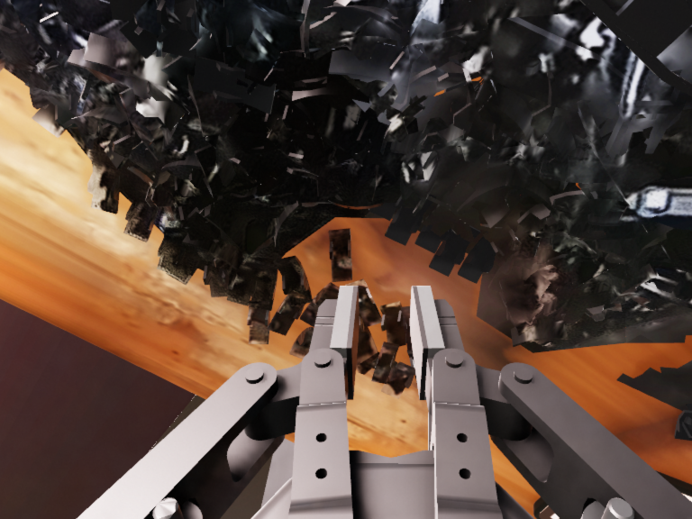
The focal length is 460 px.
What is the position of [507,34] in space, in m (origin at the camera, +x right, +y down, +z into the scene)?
(0.058, -0.081, 0.161)

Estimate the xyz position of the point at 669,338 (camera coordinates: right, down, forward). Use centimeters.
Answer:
(19.0, 4.6, 25.9)

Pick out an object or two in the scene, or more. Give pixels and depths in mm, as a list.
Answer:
- small dark strip [345, 263]: 244 mm

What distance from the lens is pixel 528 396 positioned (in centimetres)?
11.8

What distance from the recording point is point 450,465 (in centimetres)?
9.7

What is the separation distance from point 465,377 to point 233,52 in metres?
0.143

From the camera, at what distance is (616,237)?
0.204 m

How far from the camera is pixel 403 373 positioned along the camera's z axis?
10.86 inches

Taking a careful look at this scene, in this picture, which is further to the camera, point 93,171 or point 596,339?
point 596,339

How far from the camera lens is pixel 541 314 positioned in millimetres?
254

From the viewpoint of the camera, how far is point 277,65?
176 mm

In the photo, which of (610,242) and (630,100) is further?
(610,242)

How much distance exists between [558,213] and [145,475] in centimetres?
18.7

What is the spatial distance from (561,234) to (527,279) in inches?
1.45

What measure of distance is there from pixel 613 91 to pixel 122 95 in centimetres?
19.0

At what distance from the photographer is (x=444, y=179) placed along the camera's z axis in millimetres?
214

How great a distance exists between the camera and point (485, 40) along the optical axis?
0.164 metres
